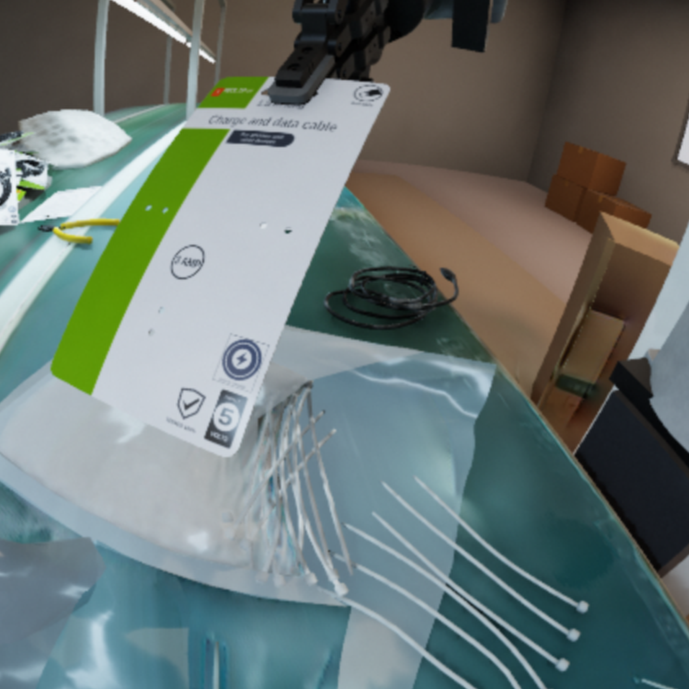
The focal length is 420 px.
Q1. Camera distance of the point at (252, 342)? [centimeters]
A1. 14.1 cm

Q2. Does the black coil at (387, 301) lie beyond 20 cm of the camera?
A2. yes

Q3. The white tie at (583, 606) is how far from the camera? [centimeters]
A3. 14.6 cm

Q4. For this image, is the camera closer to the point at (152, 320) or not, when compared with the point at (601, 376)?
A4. yes

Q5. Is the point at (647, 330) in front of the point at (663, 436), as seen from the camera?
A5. no

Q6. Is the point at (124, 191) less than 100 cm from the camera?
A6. yes

